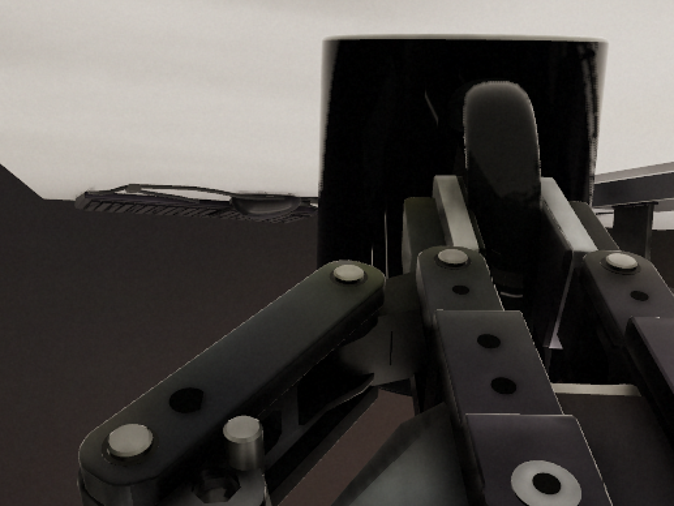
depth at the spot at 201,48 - 37.5 cm
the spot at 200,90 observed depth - 46.9 cm
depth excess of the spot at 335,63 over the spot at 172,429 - 10.8 cm
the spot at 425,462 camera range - 8.4 cm
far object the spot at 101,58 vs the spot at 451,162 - the spot at 101,58
